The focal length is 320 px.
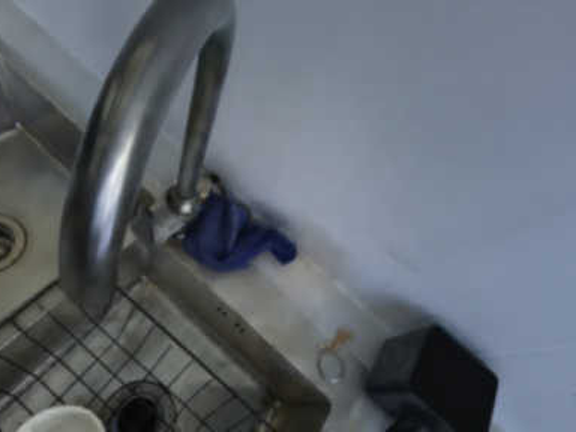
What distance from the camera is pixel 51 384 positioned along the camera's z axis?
43.5cm

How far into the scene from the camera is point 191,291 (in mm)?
476

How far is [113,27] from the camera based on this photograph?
42.7 centimetres

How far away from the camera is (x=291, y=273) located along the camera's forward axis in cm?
48.6

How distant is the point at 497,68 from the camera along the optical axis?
245 mm

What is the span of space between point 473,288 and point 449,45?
0.255 metres

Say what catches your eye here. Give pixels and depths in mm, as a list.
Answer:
- steel sink [287,333]: 439 mm
- steel tap pipe [86,249]: 109 mm
- navy blue cloth [207,236]: 401 mm
- steel tap valve [159,227]: 369 mm
- small black appliance [462,393]: 390 mm

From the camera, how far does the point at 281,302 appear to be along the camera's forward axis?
0.456m

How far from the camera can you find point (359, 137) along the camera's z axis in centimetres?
33.5

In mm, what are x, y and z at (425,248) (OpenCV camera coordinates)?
(151, 36, 378)

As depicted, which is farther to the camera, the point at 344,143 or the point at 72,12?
the point at 72,12

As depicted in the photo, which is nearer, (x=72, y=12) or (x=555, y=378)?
(x=555, y=378)

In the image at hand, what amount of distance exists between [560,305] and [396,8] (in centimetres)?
30.8

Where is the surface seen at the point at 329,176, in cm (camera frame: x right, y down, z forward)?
(4.7, -4.7, 38.7)

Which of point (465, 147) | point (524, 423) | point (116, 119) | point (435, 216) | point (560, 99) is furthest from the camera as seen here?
point (524, 423)

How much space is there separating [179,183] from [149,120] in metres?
0.256

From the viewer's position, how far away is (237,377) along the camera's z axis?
1.776 feet

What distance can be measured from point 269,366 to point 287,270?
14.6 centimetres
